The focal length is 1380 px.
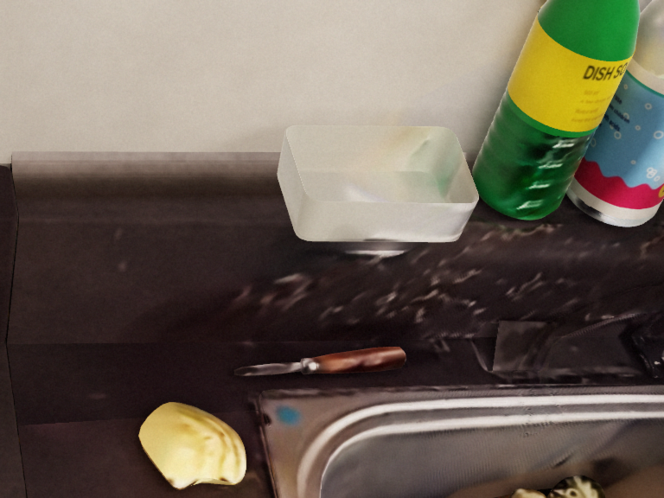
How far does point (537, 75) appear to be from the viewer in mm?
1137

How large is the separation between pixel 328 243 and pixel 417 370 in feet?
0.554

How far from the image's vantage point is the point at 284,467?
1157 mm

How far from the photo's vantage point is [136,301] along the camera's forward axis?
3.890ft

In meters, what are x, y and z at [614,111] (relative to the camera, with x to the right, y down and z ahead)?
(0.243, -0.118, 1.192)

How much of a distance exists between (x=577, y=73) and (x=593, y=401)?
34.1 centimetres

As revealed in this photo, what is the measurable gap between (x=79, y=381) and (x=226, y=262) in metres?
0.161

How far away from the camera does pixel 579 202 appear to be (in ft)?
4.097

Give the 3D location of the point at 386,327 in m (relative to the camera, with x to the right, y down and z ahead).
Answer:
(0.050, 0.073, 1.283)

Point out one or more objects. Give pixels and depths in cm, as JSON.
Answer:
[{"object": "translucent food tub", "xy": [422, 183], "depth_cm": 123.4}, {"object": "wooden handled knife", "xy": [319, 365], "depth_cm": 123.2}, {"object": "dark flat square", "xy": [517, 337], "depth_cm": 130.8}, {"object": "green bottle", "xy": [526, 138], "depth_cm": 116.8}]

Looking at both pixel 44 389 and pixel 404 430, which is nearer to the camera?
pixel 44 389

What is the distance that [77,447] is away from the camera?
1127 mm

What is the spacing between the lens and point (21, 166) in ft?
3.711

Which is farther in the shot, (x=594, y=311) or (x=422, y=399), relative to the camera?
(x=594, y=311)

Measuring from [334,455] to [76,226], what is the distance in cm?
29.7

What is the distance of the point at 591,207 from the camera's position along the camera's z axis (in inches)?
48.91

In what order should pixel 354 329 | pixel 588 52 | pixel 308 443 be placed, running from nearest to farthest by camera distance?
pixel 588 52, pixel 308 443, pixel 354 329

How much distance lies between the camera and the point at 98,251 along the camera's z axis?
1134 millimetres
